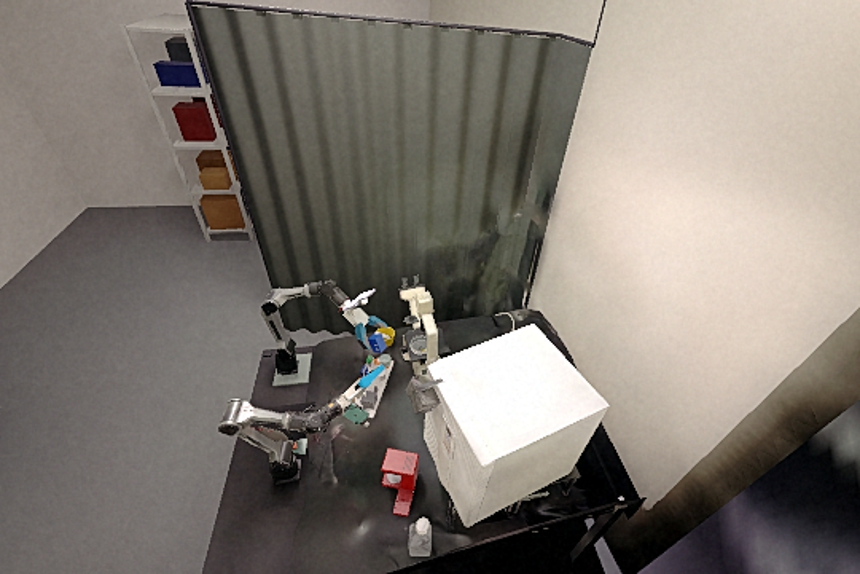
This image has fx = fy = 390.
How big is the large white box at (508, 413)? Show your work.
Real span ≈ 57.7 cm
Endpoints: (431, 455), (581, 375)
Span in the image = √((581 - 431)² + (455 - 375)²) = 170 px
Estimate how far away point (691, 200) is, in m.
1.288
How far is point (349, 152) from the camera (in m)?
2.157
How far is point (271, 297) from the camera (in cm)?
166.5
